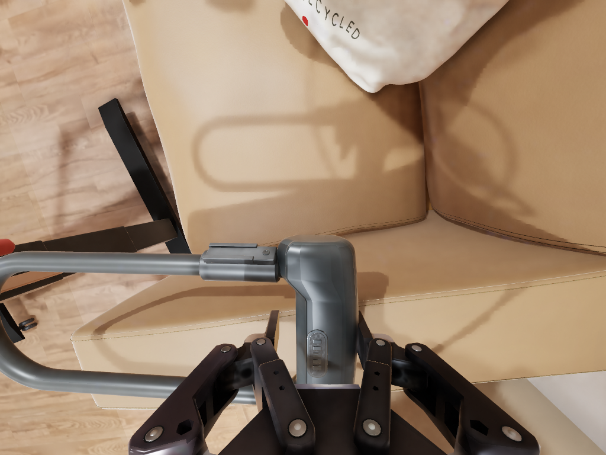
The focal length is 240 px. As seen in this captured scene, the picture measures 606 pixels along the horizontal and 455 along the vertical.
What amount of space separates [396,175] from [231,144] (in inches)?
11.88

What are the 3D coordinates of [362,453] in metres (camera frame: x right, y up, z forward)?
(0.019, -0.073, 0.078)

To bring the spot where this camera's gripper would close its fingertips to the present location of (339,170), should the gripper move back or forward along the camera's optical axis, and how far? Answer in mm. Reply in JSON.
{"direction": "forward", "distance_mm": 243}

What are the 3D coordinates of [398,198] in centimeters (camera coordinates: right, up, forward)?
(18.1, 5.4, 45.3)

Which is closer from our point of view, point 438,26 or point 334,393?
point 334,393

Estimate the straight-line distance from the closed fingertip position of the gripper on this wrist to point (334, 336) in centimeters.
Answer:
3.8

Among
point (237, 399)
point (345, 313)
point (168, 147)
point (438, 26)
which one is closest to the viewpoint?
point (345, 313)

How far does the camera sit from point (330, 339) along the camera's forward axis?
0.147 metres

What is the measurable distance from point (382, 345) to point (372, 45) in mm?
378

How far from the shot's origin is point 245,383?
129 millimetres

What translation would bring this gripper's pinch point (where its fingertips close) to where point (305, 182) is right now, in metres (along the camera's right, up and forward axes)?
(-0.006, 0.152, 0.248)

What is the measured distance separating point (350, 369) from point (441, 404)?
5.7 centimetres

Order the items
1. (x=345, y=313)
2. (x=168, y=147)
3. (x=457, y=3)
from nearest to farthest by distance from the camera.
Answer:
(x=345, y=313)
(x=457, y=3)
(x=168, y=147)

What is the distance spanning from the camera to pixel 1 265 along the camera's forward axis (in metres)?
0.169

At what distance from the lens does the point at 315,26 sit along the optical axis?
0.351m

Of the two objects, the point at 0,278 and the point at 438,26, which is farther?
the point at 438,26

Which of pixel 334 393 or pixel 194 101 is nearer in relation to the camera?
pixel 334 393

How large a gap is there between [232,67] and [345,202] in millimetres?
302

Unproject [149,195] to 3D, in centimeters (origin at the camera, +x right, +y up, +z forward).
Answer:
(-55.4, 11.4, 86.2)

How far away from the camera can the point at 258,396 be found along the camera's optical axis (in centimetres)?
11.5

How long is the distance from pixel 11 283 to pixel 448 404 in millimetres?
575

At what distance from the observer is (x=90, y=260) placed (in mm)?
164

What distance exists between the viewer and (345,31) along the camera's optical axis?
336mm

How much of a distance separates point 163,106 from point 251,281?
1.393ft

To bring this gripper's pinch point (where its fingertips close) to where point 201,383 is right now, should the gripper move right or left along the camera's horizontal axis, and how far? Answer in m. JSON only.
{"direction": "left", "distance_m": 0.055}

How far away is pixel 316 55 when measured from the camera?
15.43 inches

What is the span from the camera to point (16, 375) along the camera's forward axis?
0.184 m
